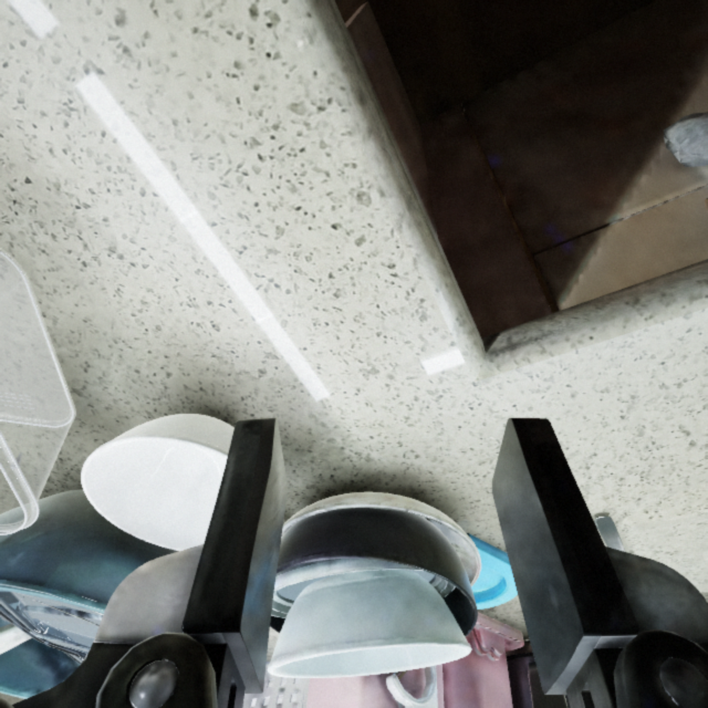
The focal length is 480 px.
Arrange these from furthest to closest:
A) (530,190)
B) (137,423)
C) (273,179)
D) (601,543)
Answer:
(530,190), (137,423), (273,179), (601,543)

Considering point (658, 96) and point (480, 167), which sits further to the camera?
point (480, 167)

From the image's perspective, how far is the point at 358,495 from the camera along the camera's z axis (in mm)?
361

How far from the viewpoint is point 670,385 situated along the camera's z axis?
0.30m

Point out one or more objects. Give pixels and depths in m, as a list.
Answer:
- light blue small bowl (360, 614): 0.315 m

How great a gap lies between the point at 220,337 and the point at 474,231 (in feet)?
1.05

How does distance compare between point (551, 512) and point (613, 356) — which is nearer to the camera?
point (551, 512)

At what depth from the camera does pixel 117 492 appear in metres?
0.34

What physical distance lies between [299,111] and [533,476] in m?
0.20

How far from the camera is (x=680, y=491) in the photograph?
0.36m

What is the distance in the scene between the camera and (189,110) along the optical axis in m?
0.22

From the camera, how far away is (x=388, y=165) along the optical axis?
0.23 m

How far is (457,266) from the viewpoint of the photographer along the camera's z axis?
47.8 centimetres

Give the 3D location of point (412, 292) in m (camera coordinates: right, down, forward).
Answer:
(0.033, -0.035, 0.271)

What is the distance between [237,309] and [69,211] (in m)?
0.10

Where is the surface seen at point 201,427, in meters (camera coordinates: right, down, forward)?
(-0.094, 0.045, 0.296)

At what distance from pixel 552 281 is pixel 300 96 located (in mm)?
262

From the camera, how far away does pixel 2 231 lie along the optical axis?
0.27 m
